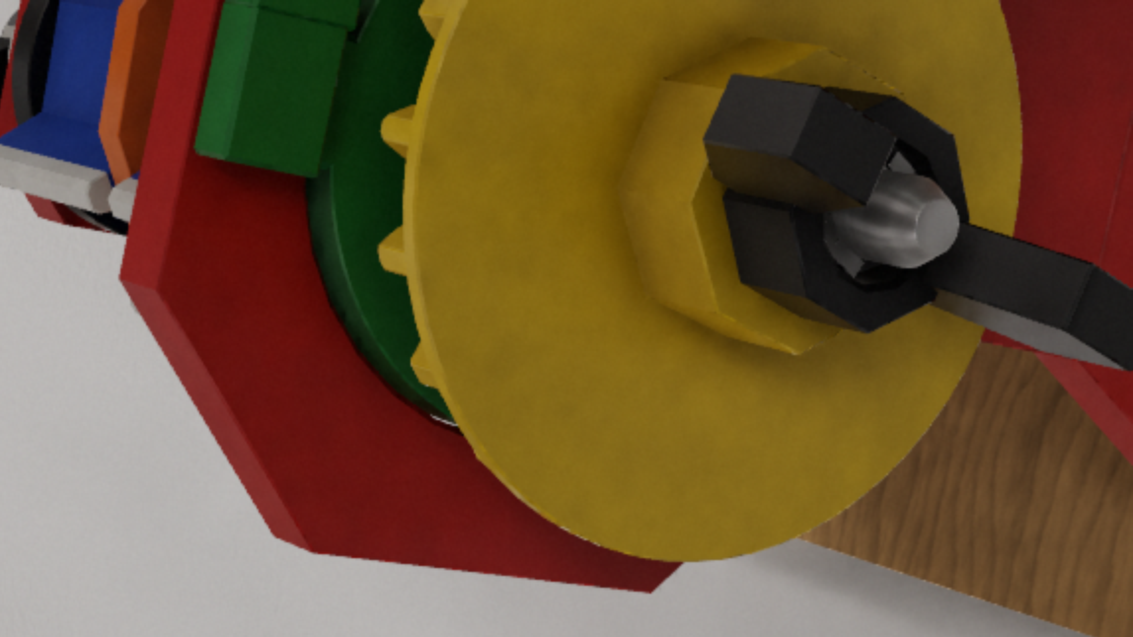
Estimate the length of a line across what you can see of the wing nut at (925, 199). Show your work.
Real span ~ 2.1 cm
Opposite edges: (909, 313), (936, 124)
Span in pixels = sqrt((936 - 909)**2 + (313 - 124)**2) = 191 px
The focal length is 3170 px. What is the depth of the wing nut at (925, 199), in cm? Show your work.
Distance = focal length * real span / span in pixels = 3170 * 2.1 / 191 = 34.9 cm
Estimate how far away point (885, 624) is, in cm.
56.7
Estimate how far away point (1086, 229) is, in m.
0.442
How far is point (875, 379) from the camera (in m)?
0.380
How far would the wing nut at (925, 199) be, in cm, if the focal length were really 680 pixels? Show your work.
Distance = focal length * real span / span in pixels = 680 * 2.1 / 191 = 7.5 cm
